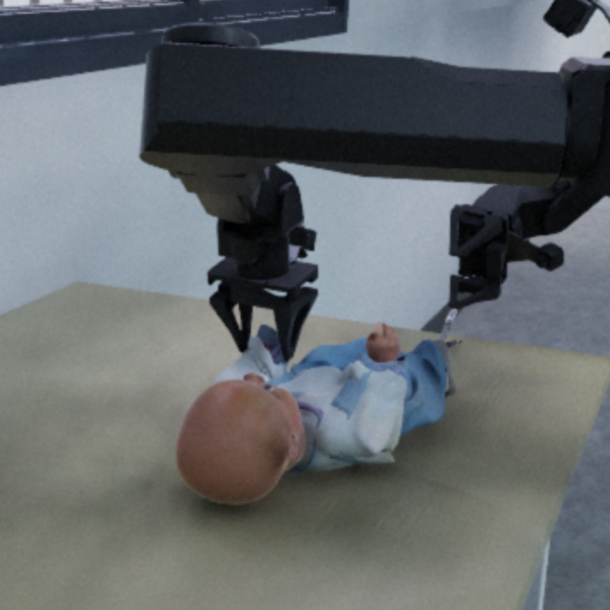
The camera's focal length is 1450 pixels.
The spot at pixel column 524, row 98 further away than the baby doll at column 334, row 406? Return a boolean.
false

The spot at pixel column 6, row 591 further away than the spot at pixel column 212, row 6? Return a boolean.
false

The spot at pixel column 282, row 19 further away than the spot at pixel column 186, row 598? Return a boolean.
true

